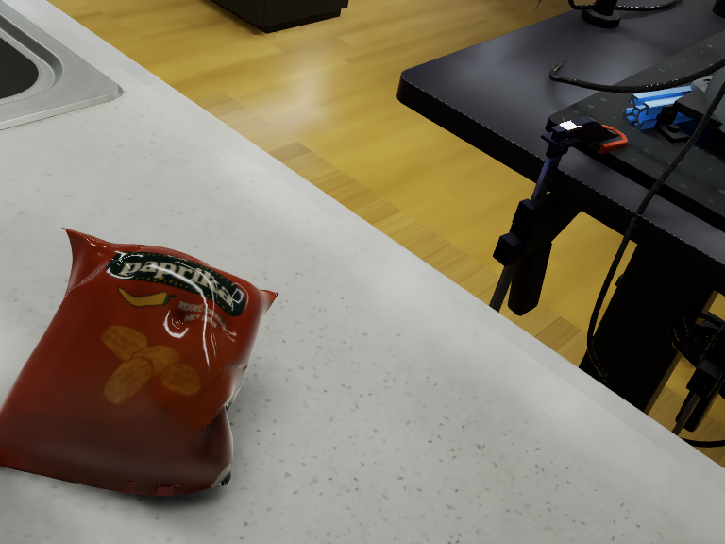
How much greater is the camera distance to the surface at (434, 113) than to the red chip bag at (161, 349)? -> 37.4 cm
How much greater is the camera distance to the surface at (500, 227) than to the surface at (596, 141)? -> 149.7 cm
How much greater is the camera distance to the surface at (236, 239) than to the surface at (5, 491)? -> 19.1 cm
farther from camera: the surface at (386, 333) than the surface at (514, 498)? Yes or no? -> yes
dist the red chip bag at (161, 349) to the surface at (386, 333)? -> 17.4 cm
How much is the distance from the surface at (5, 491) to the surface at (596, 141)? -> 55.2 cm
